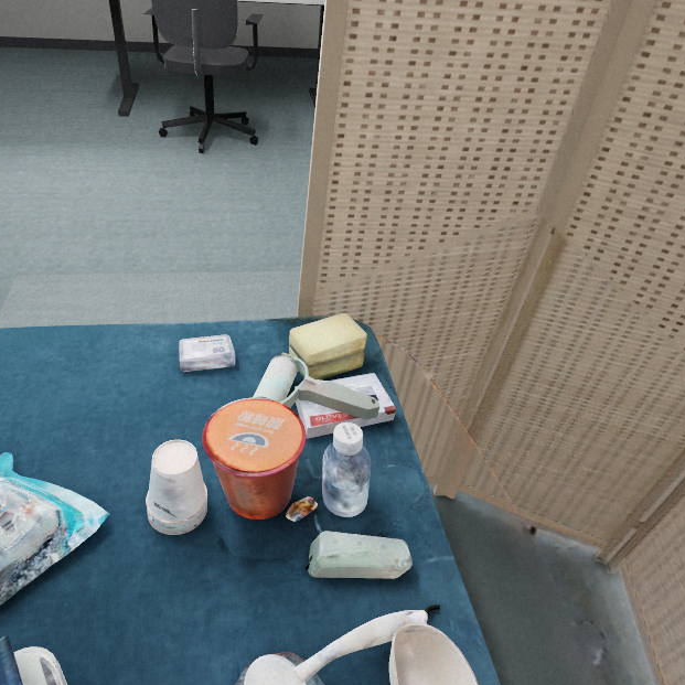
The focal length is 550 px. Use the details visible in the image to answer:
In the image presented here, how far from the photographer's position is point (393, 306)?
118.0 cm

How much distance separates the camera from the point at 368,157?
38.00 inches

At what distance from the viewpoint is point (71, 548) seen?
0.61 m

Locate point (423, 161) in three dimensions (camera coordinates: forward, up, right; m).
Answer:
(0.984, 0.309, 0.135)

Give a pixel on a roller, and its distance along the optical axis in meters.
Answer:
[312,391], 0.798 meters

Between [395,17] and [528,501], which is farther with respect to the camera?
[528,501]

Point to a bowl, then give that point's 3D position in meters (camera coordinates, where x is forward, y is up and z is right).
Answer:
(432,680), at (0.549, -0.342, 0.090)

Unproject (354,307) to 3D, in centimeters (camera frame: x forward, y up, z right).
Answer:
(116.9, 7.1, 2.1)

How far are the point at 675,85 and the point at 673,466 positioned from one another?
2.618 feet

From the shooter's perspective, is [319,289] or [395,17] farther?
[319,289]

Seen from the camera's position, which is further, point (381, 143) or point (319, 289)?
point (319, 289)

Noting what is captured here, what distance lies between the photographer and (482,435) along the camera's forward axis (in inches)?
57.54

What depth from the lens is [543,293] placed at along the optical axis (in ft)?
3.87

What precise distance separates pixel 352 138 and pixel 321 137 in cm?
5.3

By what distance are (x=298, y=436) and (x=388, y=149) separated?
1.829ft

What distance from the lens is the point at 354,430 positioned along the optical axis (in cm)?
63.5

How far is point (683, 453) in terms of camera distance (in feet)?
4.08

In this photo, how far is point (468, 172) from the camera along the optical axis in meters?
1.01

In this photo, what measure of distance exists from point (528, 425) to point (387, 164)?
751 mm

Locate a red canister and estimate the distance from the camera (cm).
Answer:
[242, 492], 62.5 cm
